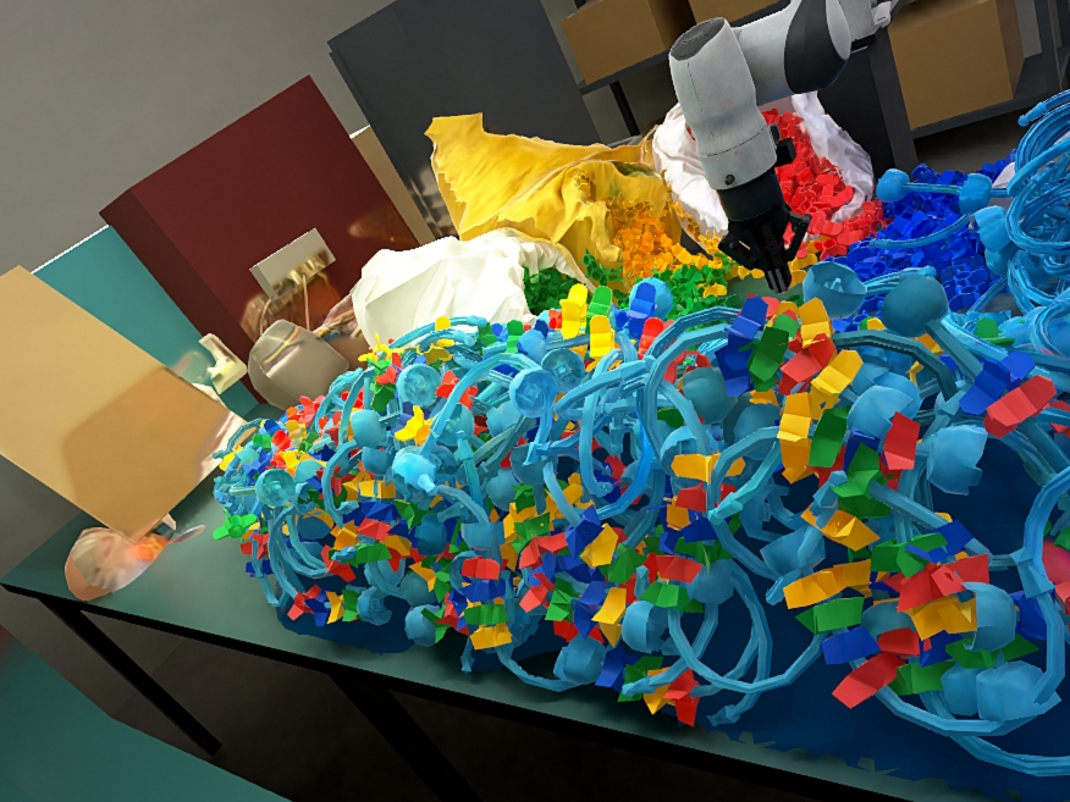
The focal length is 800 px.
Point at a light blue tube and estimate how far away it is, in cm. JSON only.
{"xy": [897, 183], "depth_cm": 116.3}
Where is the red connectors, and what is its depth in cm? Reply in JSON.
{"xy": [870, 206], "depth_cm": 125.1}
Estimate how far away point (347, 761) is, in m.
2.032
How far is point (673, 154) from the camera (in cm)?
140.4
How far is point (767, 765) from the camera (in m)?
0.639
